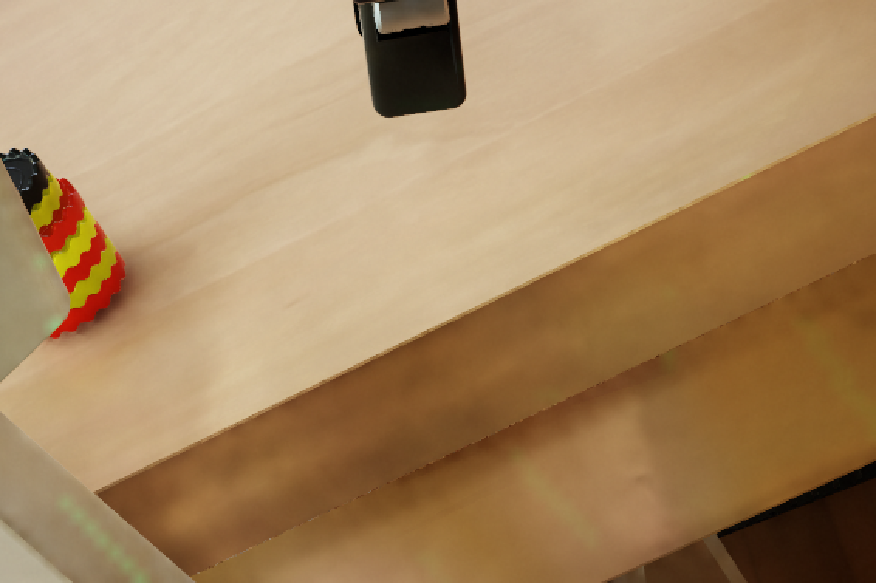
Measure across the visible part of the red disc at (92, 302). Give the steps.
Actual size: about 2.5 cm
Opposite edges: (69, 332), (125, 261)
Size in pixels = sqrt((125 - 69)^2 + (332 - 261)^2) = 90 px
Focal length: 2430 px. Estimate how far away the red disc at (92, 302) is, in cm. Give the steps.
Distance from the camera = focal length * actual size / size in pixels = 2430 * 2.5 / 90 = 67.5 cm
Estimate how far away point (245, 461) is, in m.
0.576
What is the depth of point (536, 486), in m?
0.609
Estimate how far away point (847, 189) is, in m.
0.547
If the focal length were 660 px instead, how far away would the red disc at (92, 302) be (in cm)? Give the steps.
Distance from the camera = focal length * actual size / size in pixels = 660 * 2.5 / 90 = 18.3 cm
